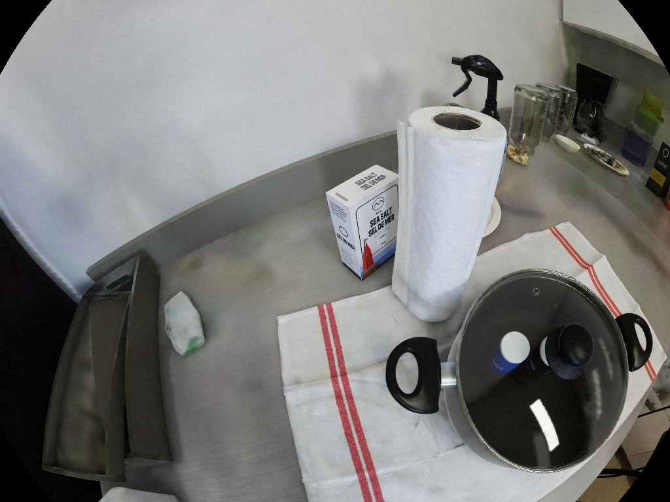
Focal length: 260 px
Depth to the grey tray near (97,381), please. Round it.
27 cm

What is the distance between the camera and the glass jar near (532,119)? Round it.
53 cm

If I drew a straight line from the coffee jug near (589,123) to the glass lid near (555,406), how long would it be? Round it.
122 cm

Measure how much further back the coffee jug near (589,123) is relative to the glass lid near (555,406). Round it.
48 cm

